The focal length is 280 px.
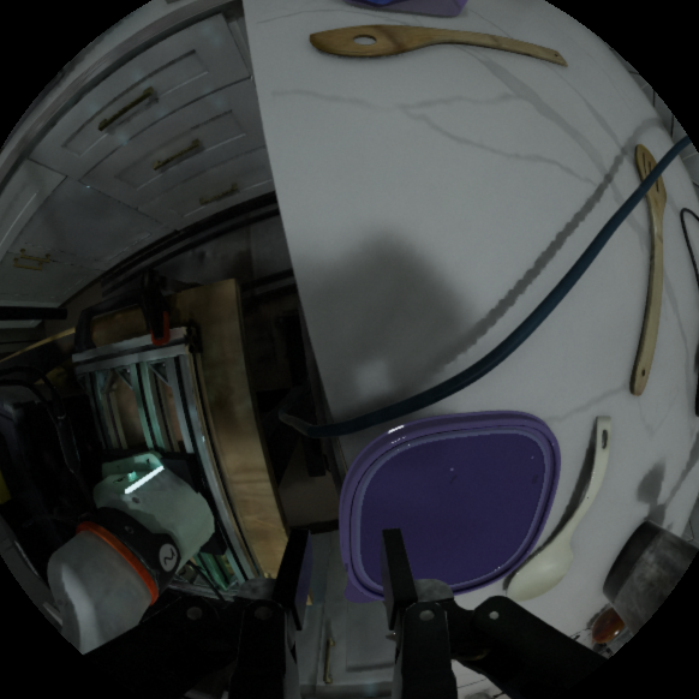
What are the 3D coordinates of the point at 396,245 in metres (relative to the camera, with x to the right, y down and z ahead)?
(0.027, -0.059, 0.148)

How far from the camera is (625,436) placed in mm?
155

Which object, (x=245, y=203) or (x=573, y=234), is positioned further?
(x=245, y=203)

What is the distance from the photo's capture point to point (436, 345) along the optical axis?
0.152 m

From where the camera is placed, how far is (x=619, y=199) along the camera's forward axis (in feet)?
0.461

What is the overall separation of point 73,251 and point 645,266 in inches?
57.93

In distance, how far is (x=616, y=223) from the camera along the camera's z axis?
98 mm

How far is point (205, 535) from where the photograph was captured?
29.0 cm

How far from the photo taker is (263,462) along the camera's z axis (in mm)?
360

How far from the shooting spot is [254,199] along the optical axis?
102.2cm

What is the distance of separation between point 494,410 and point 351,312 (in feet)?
0.349

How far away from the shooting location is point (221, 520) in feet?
1.108

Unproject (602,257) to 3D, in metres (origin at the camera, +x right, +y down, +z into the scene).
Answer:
(0.199, -0.073, 0.145)

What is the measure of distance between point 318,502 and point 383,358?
1195 mm

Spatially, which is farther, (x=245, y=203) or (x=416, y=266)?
(x=245, y=203)

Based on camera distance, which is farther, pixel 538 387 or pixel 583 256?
pixel 538 387

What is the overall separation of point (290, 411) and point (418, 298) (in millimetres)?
533
